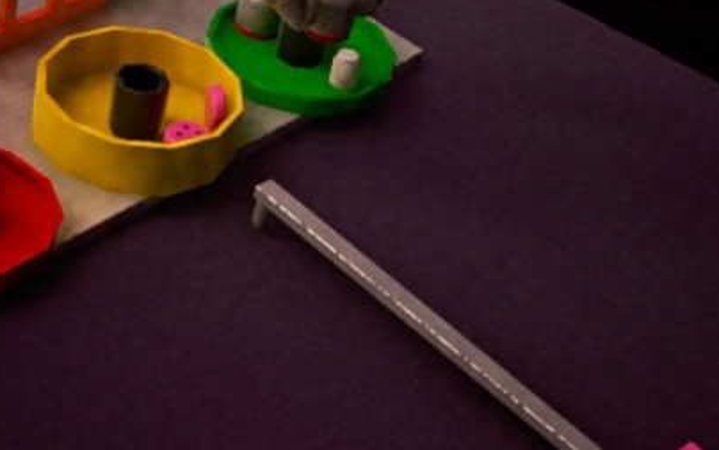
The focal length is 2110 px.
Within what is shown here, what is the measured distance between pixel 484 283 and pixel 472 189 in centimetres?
5.6

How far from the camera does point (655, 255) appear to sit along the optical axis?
793mm

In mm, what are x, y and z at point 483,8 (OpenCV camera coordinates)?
(53, -94, 909)

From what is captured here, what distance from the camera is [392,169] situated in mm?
804

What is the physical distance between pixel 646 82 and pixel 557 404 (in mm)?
216

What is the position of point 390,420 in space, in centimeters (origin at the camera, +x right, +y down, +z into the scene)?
(1.0, 6.4, 69.4)

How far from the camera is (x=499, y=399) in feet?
2.30

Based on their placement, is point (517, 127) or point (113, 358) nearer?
point (113, 358)

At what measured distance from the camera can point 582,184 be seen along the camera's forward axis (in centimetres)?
82.0

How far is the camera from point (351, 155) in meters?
0.81

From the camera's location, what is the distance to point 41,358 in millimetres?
687

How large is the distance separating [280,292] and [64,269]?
7.5 centimetres

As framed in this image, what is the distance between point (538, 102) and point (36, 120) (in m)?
0.21

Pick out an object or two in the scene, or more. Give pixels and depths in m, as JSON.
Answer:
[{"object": "yellow dish", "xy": [127, 77], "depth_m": 0.771}]

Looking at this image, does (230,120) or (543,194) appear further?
(543,194)

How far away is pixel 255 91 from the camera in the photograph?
2.646 ft

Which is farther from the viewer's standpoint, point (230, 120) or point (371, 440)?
point (230, 120)

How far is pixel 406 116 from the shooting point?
83.4 cm
